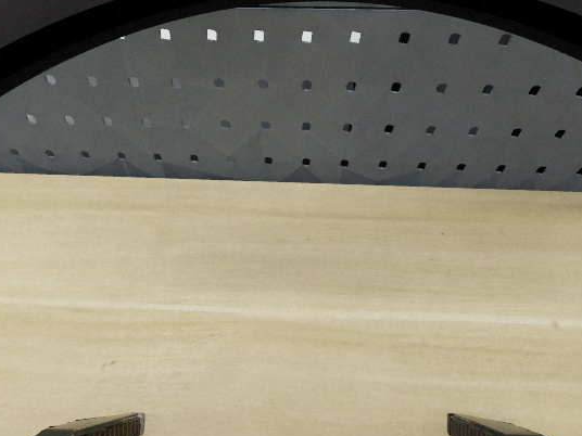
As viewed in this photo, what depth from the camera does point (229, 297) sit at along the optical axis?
17.3 cm

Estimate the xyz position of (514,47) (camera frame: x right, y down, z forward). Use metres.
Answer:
(0.114, -0.087, 0.186)

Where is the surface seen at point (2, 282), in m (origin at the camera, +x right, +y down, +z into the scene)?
(-0.142, 0.032, 0.184)

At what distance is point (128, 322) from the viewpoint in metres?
0.164

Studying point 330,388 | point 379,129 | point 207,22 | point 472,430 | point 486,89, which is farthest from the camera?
point 486,89

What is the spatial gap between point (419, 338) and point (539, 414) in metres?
0.048

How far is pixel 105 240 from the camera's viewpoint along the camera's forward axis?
8.11 inches

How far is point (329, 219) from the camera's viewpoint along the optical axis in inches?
8.49

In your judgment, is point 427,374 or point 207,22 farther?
point 207,22

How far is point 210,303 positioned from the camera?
0.562 feet

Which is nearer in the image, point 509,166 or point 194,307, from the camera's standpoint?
point 194,307

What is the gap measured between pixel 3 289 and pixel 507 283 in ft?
0.810

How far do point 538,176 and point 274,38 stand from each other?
18.4 centimetres

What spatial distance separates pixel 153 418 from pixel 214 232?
10.1cm

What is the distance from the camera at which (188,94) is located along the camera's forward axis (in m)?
0.219

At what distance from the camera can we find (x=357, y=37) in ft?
1.571

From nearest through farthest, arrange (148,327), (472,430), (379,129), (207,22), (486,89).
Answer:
(472,430) → (148,327) → (207,22) → (379,129) → (486,89)

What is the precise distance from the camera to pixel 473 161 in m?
0.229

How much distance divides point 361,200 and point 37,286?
0.181 meters

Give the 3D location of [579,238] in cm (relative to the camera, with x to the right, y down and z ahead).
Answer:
(16.2, 1.1, 19.9)

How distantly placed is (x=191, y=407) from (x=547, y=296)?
0.167 m

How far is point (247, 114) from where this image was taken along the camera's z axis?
224mm

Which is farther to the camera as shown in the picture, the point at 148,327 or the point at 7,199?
the point at 7,199
